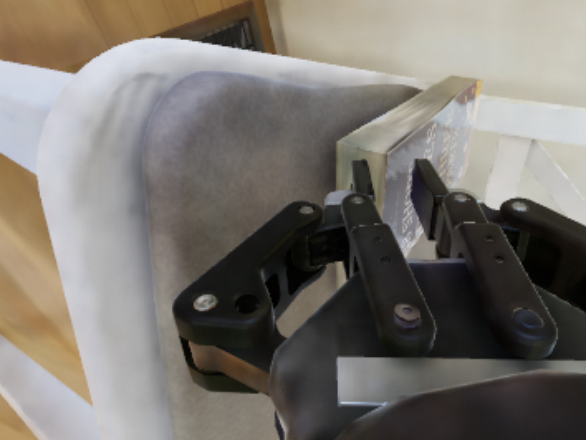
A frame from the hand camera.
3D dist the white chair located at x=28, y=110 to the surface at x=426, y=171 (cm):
16.8
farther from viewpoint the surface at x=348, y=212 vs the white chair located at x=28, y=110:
white chair located at x=28, y=110
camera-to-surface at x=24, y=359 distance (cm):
51.5
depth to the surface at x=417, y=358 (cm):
7.1
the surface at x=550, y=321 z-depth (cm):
6.9
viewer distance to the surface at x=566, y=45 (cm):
43.7
